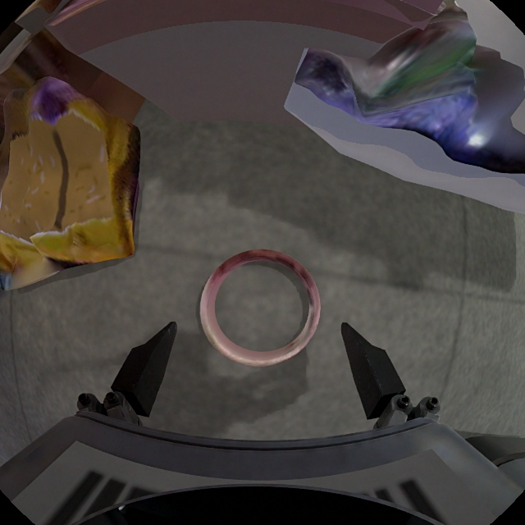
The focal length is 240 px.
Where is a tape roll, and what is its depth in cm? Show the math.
Position in the image: (210, 288)
Edge pixels: (200, 308), (320, 308)
Span in pixels = 320 − 200 = 120 px
Actual span ≈ 8.1 cm
Distance = focal length × actual span / span in pixels = 240 × 8.1 / 120 = 16.2 cm
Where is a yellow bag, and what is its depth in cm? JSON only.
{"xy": [89, 183], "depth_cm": 13.7}
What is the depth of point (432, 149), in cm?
7.6
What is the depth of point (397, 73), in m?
0.076
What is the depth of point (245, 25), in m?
0.068
